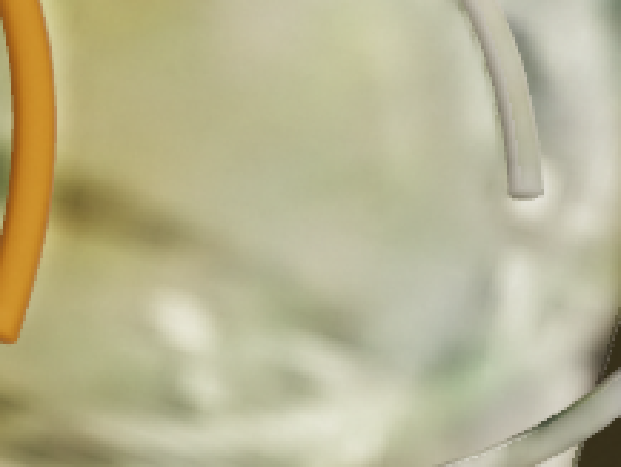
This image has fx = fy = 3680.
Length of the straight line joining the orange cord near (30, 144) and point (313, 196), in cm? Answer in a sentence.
A straight line from the orange cord near (30, 144) to point (313, 196) would be 2.9 cm long.
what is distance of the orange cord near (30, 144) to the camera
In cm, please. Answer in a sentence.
In camera coordinates, the orange cord near (30, 144) has a depth of 35.8 cm.
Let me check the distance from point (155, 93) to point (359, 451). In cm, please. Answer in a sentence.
The 3D distance between point (155, 93) and point (359, 451) comes to 4.2 cm.
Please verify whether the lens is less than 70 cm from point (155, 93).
Yep
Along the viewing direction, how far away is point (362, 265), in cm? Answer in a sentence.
Seen from the camera, point (362, 265) lies at a depth of 36.1 cm.
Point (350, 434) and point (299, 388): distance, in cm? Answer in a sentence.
As the crow flies, point (350, 434) to point (299, 388) is 0.7 cm.
